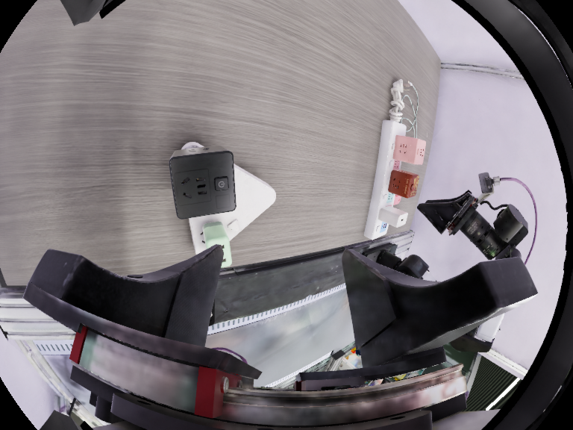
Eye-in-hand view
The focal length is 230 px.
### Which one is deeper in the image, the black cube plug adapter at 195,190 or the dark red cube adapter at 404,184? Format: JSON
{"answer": "dark red cube adapter"}

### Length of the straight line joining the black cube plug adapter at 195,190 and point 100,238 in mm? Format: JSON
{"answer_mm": 164}

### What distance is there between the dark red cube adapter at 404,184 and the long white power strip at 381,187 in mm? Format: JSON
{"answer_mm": 57}

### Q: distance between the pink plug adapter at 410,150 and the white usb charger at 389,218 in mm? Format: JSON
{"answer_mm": 167}

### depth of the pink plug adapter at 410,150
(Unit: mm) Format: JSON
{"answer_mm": 442}

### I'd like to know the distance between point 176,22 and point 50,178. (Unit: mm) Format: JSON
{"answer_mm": 238}

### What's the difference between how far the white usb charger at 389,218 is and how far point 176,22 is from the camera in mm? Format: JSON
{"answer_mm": 321}

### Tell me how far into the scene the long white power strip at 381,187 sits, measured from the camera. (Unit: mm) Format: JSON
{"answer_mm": 504}

